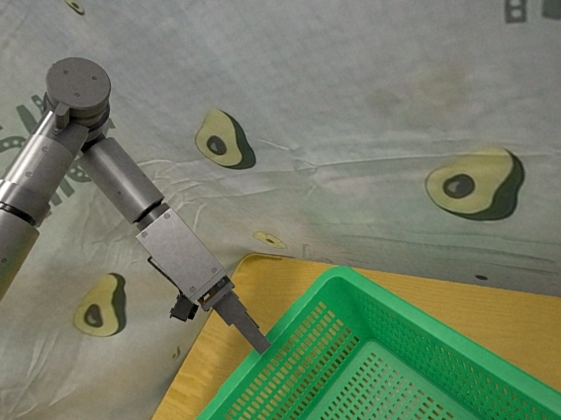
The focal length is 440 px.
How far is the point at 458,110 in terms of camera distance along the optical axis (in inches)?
13.47

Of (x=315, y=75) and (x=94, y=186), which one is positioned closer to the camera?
(x=315, y=75)

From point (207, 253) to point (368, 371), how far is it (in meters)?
0.245

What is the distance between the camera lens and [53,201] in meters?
0.540

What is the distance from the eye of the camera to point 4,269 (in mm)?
353

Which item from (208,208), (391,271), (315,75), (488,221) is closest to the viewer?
(315,75)

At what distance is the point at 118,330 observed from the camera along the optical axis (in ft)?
2.036

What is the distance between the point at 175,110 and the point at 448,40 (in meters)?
0.297

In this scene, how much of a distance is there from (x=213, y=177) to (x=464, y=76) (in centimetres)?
34.9

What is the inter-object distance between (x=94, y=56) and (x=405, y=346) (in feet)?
1.487

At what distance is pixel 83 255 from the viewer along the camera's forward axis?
57.3 cm

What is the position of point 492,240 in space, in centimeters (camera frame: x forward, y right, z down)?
(44.7, 21.0, 3.0)

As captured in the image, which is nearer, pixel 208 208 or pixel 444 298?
pixel 444 298

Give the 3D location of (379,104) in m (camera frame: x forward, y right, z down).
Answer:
(0.372, 0.083, -0.089)

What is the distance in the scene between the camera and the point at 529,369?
43.7cm

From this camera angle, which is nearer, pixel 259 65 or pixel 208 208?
pixel 259 65

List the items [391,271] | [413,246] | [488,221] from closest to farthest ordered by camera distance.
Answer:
[488,221] < [413,246] < [391,271]

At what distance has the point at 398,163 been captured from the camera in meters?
0.425

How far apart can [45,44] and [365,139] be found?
36.9 centimetres

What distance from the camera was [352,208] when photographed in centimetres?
51.8

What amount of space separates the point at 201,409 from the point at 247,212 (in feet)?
0.937

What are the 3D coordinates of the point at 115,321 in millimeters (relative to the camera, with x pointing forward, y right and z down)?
(616, -233, 157)

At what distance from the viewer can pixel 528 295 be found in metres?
0.479
